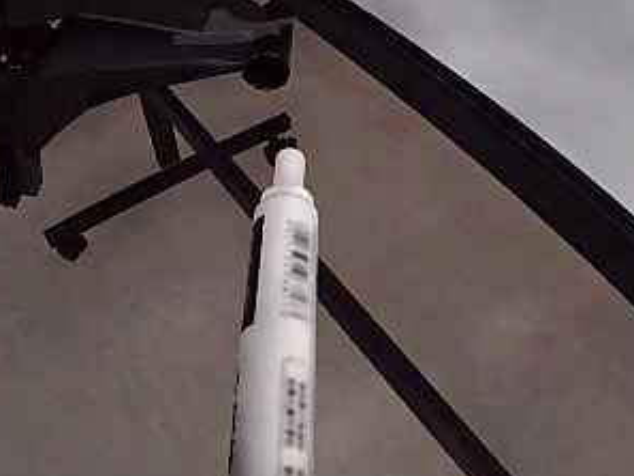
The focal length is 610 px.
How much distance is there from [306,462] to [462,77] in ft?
0.86

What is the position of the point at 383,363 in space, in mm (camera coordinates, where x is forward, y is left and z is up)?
(614, -69, -130)

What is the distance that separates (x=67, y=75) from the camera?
0.17 meters

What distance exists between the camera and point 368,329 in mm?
626

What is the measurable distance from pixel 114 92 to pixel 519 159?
0.657ft

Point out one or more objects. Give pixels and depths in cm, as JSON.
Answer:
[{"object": "black marker cap", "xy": [274, 62], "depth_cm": 18.8}, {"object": "marker pen", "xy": [265, 464], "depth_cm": 9.7}]

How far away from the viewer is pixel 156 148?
1.08m

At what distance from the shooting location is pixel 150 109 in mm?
1012

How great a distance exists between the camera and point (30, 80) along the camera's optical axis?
0.17 metres

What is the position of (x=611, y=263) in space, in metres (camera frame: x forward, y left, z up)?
(0.247, -0.131, -0.010)

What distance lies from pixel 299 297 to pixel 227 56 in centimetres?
10.0

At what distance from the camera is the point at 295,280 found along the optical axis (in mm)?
122

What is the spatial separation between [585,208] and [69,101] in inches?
9.12

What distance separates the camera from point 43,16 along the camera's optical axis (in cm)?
14.7

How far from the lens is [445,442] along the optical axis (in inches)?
22.33
